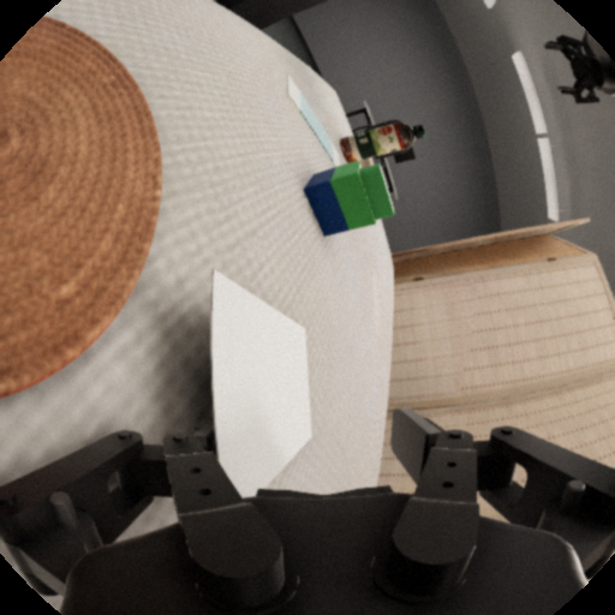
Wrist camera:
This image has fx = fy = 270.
**Question:** Estimate how much forward motion is left before the fingertips draw even with the green block located at x=351, y=192.
**Answer:** Approx. 13.6 cm.

**Question:** Move the jaws to point at the green block located at x=351, y=192: how far each way?
**Answer:** Roughly 4.2 cm right and 19.0 cm up.

**Question:** What is the remaining forward travel for the fingers to reach the blue block located at x=324, y=190?
**Answer:** 14.0 cm ahead.

